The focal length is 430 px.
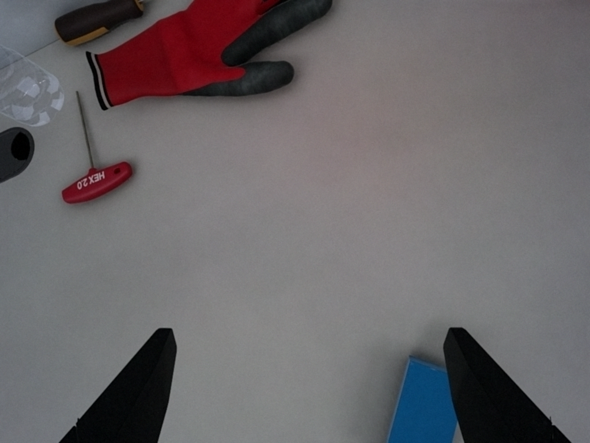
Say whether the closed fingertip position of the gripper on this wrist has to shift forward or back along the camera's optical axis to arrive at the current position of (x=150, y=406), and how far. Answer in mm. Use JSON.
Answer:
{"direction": "back", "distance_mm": 20}

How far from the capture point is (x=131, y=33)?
478 millimetres

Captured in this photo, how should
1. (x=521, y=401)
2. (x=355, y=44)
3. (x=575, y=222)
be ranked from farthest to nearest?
(x=355, y=44) → (x=575, y=222) → (x=521, y=401)

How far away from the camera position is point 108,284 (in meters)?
0.423

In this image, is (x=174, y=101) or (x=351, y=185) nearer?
(x=351, y=185)

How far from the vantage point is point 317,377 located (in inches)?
14.13

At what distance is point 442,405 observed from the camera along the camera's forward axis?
0.974 ft

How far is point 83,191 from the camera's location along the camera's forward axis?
0.435m

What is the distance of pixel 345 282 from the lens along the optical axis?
369 millimetres

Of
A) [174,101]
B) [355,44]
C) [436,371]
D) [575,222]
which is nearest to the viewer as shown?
[436,371]

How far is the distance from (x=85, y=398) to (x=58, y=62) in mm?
371

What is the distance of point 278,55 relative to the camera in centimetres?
42.9

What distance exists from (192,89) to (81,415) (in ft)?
1.075

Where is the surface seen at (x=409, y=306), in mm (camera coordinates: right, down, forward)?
(94, 70, 353)

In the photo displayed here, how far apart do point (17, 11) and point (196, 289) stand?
0.356 metres

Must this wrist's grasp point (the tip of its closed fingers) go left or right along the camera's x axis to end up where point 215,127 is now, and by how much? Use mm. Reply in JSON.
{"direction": "left", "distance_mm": 84}

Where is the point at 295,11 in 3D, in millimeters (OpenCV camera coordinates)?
(0, -196, 401)

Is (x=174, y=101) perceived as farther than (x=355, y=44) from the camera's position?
Yes

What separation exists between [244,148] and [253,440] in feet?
0.858

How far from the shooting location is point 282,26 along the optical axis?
408mm

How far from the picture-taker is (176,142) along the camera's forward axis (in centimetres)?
43.7

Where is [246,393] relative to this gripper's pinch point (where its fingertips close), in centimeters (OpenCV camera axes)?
(-4.6, 11.2, 24.1)

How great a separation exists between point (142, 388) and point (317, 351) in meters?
0.273

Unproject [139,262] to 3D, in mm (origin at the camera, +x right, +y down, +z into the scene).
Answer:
(-152, 40, 420)

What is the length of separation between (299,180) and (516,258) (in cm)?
19.3

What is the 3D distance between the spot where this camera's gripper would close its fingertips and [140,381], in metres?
0.049

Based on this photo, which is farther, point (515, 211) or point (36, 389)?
point (36, 389)
